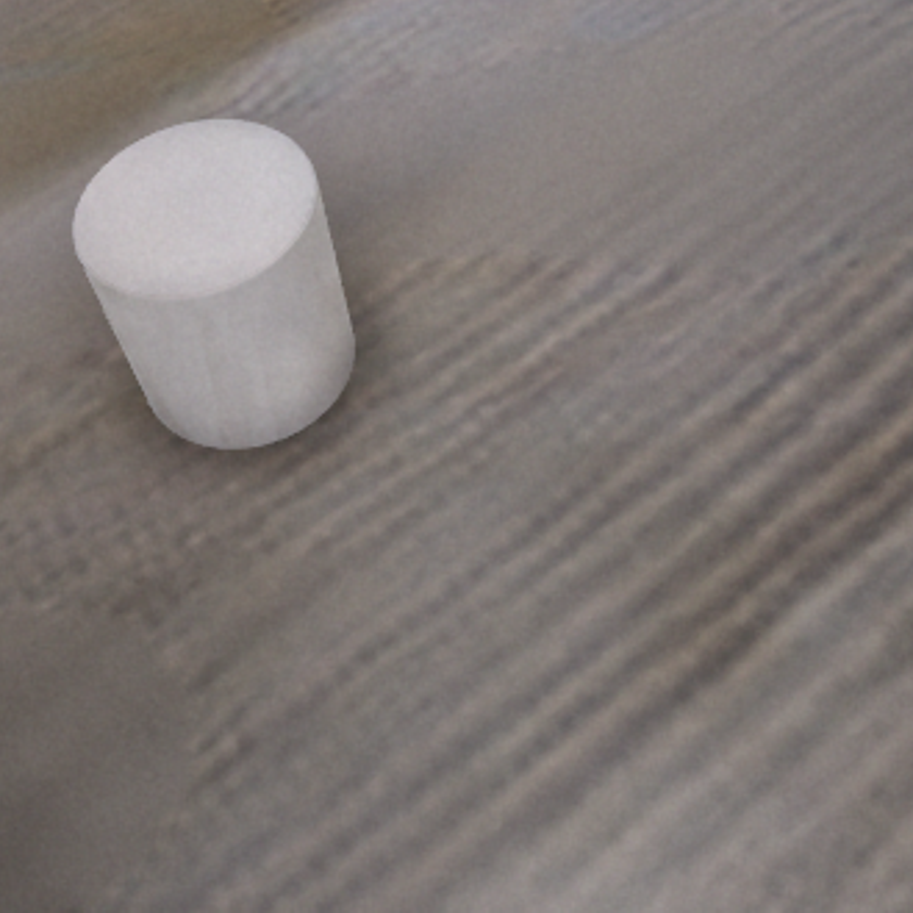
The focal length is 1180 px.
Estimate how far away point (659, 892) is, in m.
0.111
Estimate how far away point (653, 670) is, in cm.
12.4
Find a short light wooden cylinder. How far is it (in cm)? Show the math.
Position in the image: (251, 331)
Edges: (167, 127), (271, 441)
Apparent span = √((271 − 167)² + (441 − 127)²) = 331 px
Real span ≈ 4.0 cm
Depth = focal length × real span ÷ apparent span = 1180 × 4.0 ÷ 331 = 14.3 cm
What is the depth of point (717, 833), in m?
0.114
